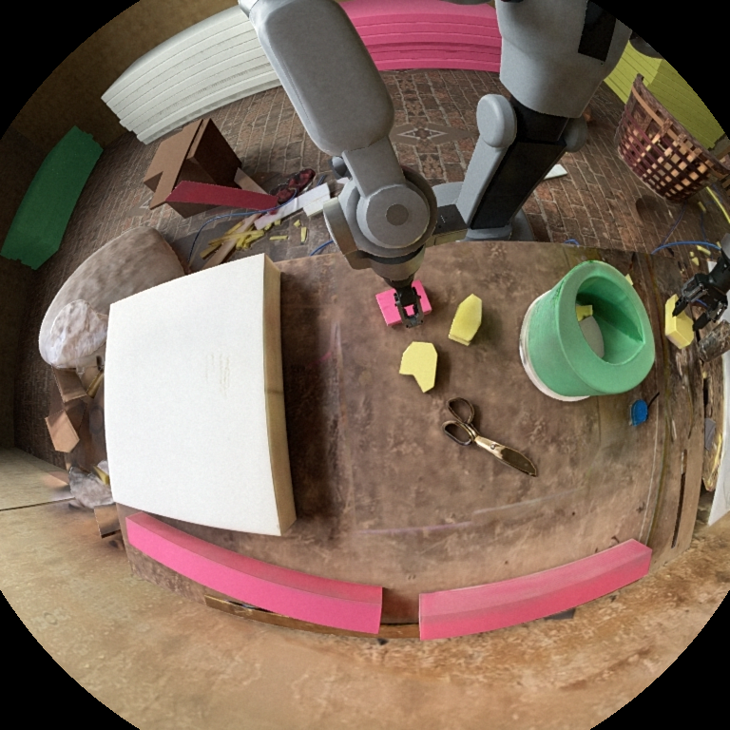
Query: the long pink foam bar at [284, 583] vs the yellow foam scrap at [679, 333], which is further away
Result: The long pink foam bar
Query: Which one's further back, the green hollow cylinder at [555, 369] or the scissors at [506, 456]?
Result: The scissors
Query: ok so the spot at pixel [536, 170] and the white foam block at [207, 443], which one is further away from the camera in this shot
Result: The spot at pixel [536, 170]
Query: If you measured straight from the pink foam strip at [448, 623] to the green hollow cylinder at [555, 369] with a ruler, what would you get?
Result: About 51.1 cm
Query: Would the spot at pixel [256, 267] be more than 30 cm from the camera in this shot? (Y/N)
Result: Y
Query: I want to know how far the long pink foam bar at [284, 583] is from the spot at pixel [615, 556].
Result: About 73.7 cm
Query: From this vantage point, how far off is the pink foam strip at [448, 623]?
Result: About 39.8 cm
